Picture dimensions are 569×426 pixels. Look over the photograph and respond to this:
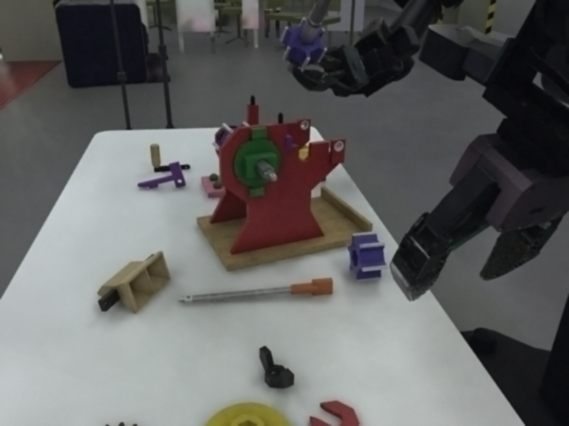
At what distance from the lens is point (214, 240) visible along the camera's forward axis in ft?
2.75

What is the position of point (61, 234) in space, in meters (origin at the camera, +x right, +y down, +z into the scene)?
(-0.376, 0.037, 0.877)

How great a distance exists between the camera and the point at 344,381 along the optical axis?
583 mm

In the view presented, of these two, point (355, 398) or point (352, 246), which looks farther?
point (352, 246)

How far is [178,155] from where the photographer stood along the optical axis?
1238 millimetres

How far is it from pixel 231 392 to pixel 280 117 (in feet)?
1.24

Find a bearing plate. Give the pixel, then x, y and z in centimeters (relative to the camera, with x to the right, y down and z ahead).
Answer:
[255,149], at (-4.1, -9.0, 73.8)

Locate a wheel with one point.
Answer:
[310, 52]

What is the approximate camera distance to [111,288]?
696 millimetres

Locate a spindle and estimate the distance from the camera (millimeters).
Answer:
(313, 288), 721 millimeters

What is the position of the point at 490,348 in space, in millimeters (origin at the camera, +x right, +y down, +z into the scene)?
(521, 344, 1317)

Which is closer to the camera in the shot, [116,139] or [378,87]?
[378,87]

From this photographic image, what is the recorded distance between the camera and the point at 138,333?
0.65m

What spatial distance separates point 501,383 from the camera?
1233mm

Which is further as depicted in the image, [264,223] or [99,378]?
[264,223]

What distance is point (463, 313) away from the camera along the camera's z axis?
1978 millimetres

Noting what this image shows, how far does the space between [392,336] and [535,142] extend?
37.0cm

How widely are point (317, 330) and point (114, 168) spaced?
691mm

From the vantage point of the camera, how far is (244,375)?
0.59 metres

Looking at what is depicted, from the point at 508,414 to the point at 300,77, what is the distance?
1.923 ft

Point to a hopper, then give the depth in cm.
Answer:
(141, 283), 71.4 cm
